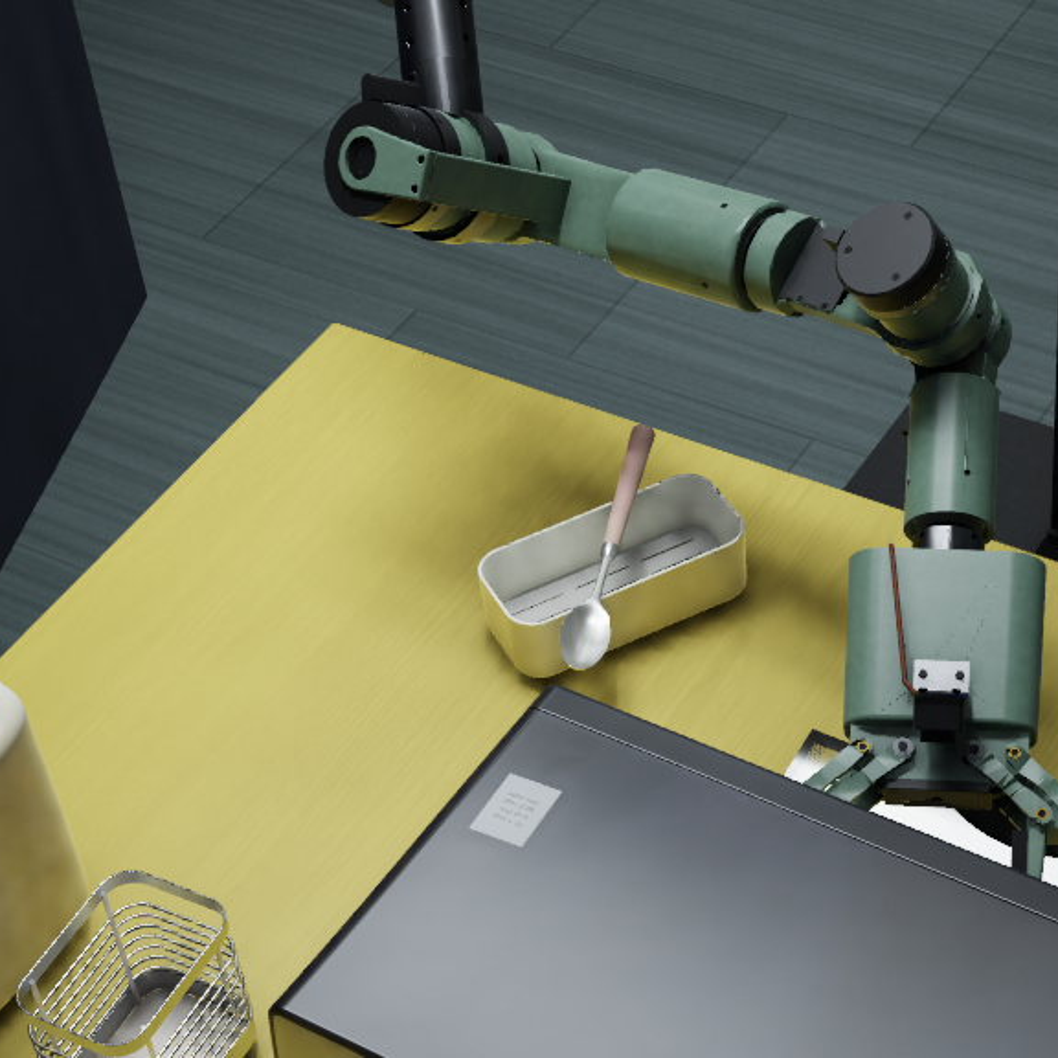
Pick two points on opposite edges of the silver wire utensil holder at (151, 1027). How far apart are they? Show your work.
Physical span ~ 10.3 cm
Edges: (35, 964), (240, 964)
Span in pixels = 240 - 35 = 205 px
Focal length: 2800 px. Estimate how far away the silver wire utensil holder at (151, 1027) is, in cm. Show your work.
Distance from the camera = focal length * physical span / span in pixels = 2800 * 10.3 / 205 = 140.7 cm
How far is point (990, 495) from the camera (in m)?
1.431
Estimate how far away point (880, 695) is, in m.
1.377
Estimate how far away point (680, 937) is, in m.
1.248
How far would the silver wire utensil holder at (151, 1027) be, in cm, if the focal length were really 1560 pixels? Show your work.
Distance from the camera = focal length * physical span / span in pixels = 1560 * 10.3 / 205 = 78.4 cm
